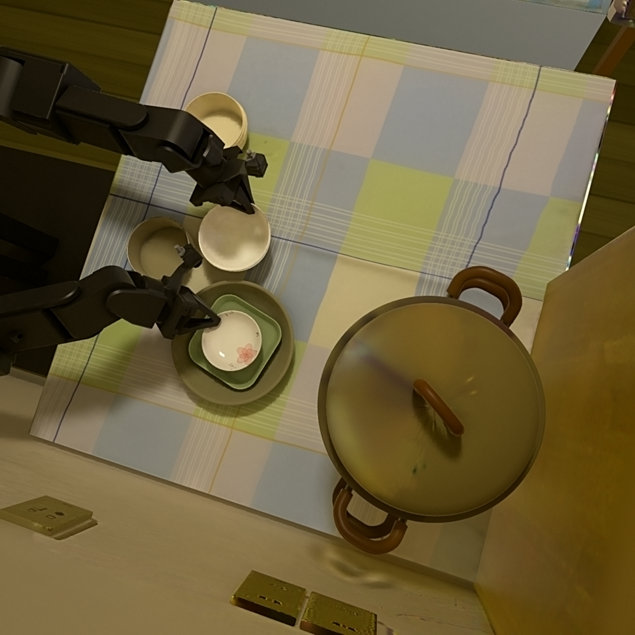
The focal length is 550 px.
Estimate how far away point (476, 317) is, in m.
0.654
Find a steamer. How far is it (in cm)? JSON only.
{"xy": [398, 533], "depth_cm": 68.0}
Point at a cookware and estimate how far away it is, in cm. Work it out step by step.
Pixel: (459, 448)
Edges: (317, 409), (545, 409)
Size in pixels = 545 - 317 = 228 px
Real size ≈ 27.2 cm
Depth = focal length * real size / size in pixels = 550 * 27.2 / 228 = 65.6 cm
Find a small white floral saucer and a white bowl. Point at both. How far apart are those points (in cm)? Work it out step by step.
Small white floral saucer: pixel (238, 327), depth ≈ 92.4 cm
White bowl: pixel (248, 243), depth ≈ 96.3 cm
Gap across the image ≈ 14.6 cm
Depth gap = 96.3 - 92.4 = 3.9 cm
Straight-line distance = sqrt(gap across the image^2 + depth gap^2) = sqrt(14.6^2 + 3.9^2) = 15.1 cm
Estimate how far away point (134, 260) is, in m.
0.965
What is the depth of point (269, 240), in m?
0.905
